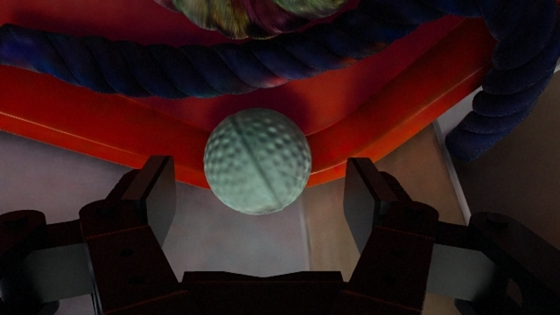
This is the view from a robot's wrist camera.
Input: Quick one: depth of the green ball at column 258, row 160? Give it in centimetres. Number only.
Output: 14.8
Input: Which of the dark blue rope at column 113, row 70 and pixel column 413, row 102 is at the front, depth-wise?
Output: dark blue rope at column 113, row 70
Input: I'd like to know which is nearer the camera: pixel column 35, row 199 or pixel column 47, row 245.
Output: pixel column 47, row 245
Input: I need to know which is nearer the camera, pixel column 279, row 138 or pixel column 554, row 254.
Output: pixel column 554, row 254
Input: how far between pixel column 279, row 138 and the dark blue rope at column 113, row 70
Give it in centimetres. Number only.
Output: 5.6
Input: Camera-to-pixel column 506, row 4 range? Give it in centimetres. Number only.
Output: 10.8
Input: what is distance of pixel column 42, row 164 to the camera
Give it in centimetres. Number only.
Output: 15.8
